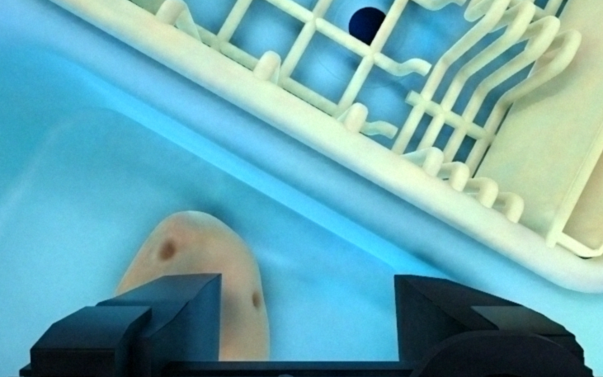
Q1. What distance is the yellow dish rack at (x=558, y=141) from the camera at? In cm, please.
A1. 11.8 cm.

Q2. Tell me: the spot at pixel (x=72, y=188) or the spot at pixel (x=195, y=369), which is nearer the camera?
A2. The spot at pixel (x=195, y=369).

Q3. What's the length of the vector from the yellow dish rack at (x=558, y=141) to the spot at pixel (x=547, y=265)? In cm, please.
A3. 3.6 cm.

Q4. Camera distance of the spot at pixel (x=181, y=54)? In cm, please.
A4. 9.6 cm.

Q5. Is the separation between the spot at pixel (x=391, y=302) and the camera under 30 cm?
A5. Yes.

